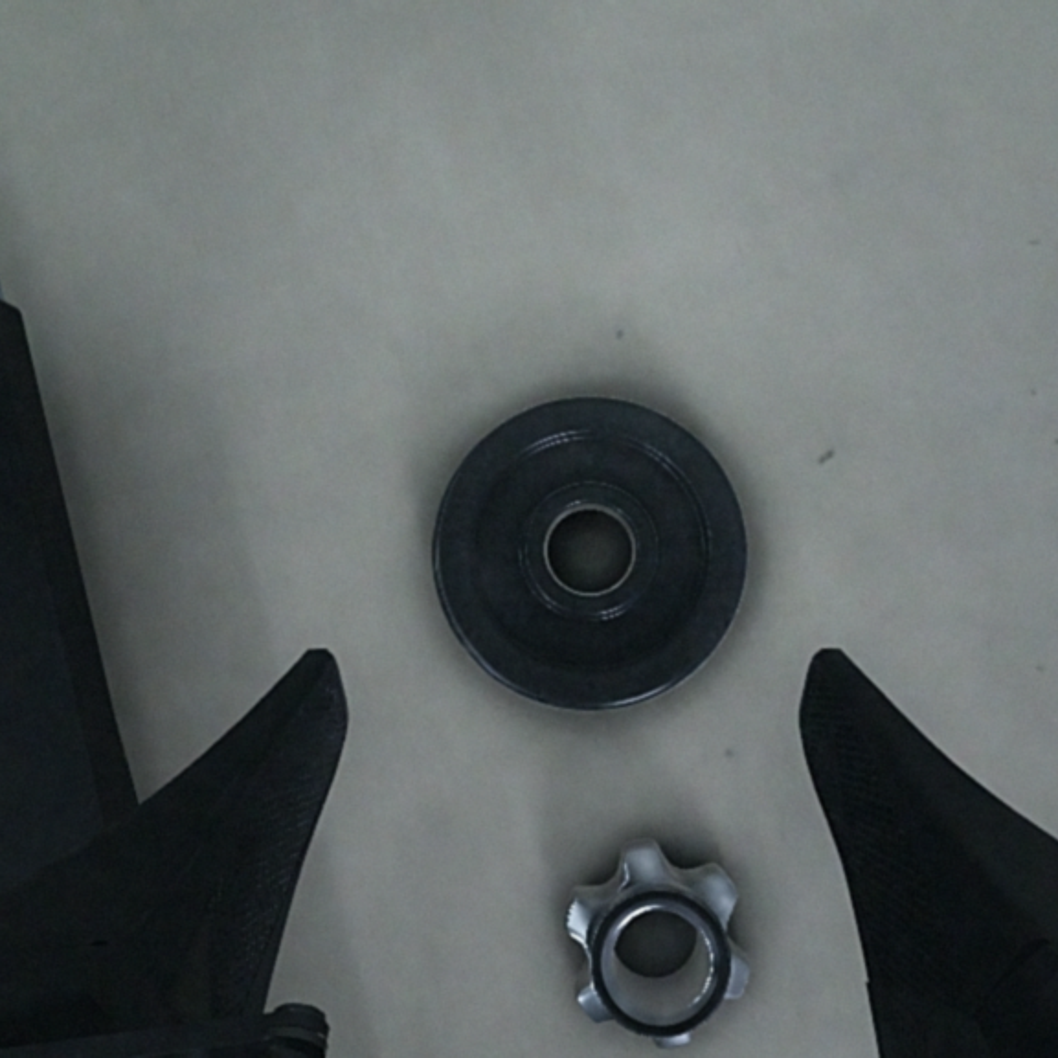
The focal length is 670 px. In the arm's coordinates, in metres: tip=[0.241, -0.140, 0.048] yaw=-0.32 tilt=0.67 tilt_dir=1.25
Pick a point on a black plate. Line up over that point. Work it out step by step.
Black plate: at (671, 539)
Going straight down, the gripper lands at: (575, 662)
Offset right in the image ≈ 0.028 m
Offset up in the image ≈ 0.034 m
Image right, in the arm's axes = (cos(yaw), sin(yaw)) = (cos(-0.32), sin(-0.32)) = (0.949, -0.315)
Image up, in the arm's axes = (-sin(yaw), cos(yaw)) = (0.315, 0.949)
Move = offset right * image right + offset up * image up = 0.028 * (0.949, -0.315) + 0.034 * (0.315, 0.949) = (0.037, 0.023) m
Target = tip + move = (0.241, -0.140) + (0.037, 0.023) = (0.278, -0.117) m
Length of the move = sqrt(0.037^2 + 0.023^2) = 0.044 m
Already lined up (within 0.02 m)? 0.044 >= 0.02, so no
